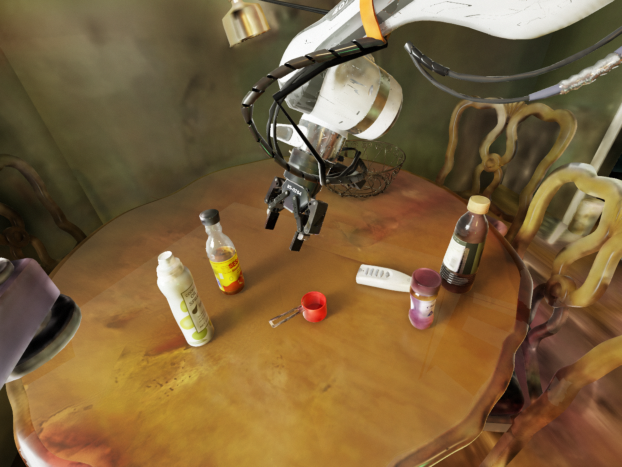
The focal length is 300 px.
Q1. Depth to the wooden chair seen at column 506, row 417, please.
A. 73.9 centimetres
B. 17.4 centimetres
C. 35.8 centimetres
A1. A.

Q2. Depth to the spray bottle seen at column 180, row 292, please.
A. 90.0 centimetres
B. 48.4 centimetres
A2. B.

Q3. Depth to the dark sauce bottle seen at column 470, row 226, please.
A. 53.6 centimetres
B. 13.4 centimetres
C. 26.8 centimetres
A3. A.

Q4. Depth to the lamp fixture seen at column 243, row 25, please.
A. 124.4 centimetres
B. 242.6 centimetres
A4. A.

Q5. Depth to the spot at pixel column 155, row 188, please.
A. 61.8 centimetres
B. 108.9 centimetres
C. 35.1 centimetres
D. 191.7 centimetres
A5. D.

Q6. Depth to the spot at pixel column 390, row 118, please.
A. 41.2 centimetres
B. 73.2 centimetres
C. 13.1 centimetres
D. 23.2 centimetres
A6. A.

